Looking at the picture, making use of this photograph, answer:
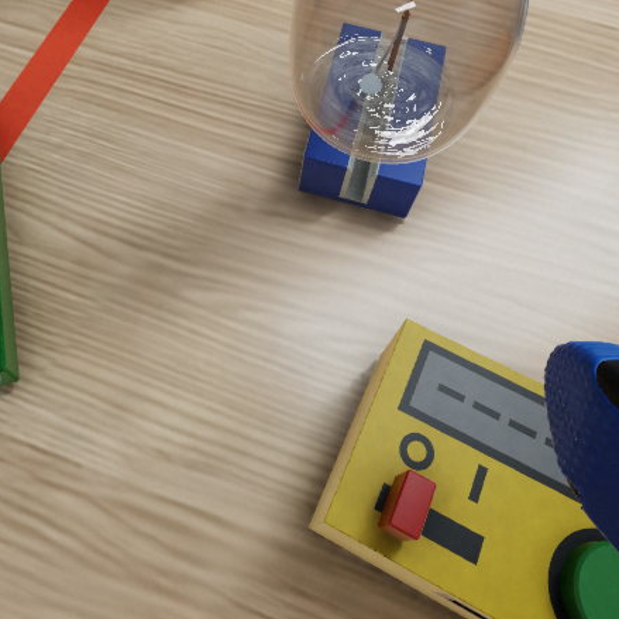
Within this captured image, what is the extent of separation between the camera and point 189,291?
0.875 ft

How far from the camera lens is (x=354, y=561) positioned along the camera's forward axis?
0.794 ft

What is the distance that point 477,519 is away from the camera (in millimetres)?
205

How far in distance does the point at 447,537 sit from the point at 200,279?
0.442 ft

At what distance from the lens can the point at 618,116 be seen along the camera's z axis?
0.32 metres

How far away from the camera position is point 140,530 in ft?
0.78

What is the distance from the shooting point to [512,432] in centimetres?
21.5

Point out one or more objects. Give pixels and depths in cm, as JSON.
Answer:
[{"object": "clear glass electroscope", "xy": [442, 27], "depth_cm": 18.8}]

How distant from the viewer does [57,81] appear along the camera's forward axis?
0.29 m

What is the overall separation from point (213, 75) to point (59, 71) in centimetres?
8.0

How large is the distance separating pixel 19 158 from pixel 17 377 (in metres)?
0.11

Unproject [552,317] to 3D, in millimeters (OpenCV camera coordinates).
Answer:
(103, -1, 281)

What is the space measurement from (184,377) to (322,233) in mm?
87

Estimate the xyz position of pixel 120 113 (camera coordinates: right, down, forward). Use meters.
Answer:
(-0.095, -0.100, 0.292)

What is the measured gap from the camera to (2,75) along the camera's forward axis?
0.29 m
